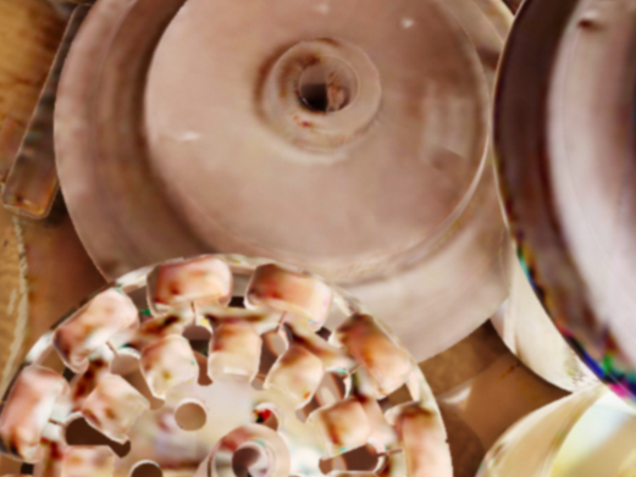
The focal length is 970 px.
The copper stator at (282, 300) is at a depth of 253 mm.
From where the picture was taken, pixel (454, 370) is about 363 mm away.
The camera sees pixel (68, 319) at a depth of 245 mm.
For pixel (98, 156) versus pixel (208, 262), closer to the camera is pixel (208, 262).
